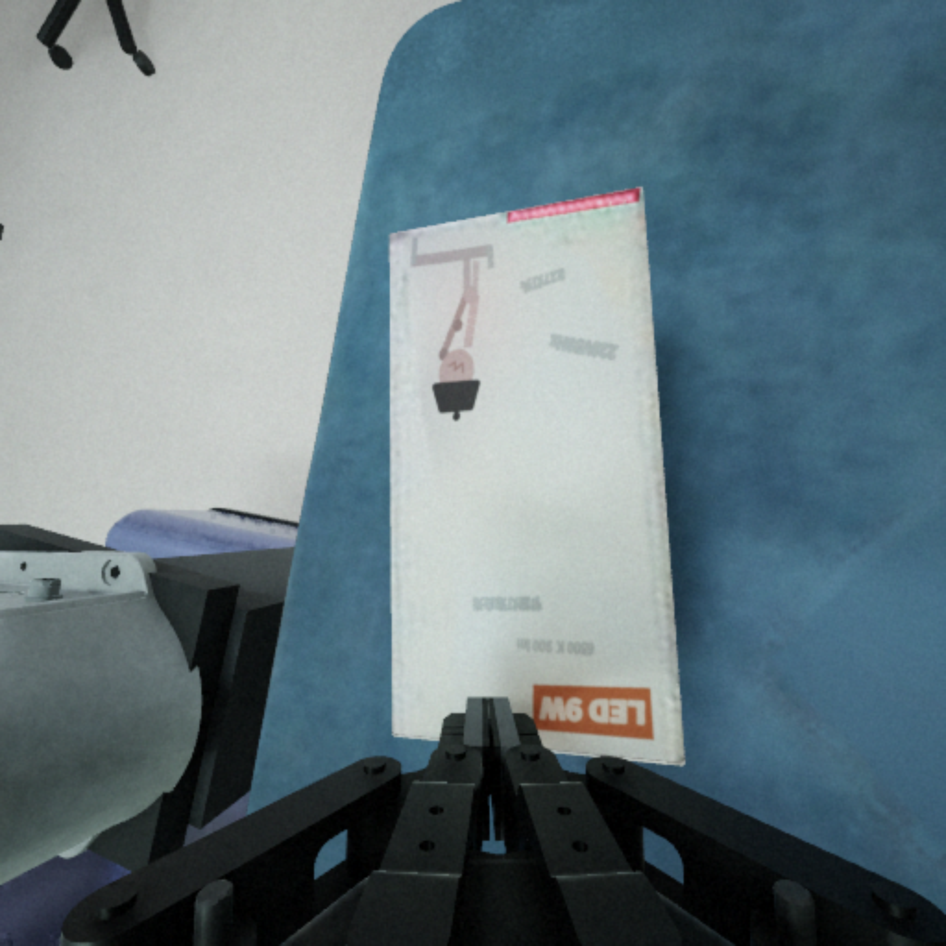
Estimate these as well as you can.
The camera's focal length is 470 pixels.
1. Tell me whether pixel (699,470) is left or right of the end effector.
Right
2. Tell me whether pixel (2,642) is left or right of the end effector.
Left
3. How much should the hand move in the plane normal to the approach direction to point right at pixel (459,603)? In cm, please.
Left: 1 cm; up: 4 cm
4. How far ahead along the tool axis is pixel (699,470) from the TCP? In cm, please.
9 cm
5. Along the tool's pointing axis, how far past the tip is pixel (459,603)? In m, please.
0.03 m
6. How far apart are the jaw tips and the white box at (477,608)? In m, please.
0.04 m
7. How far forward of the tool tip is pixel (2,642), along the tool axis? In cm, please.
7 cm
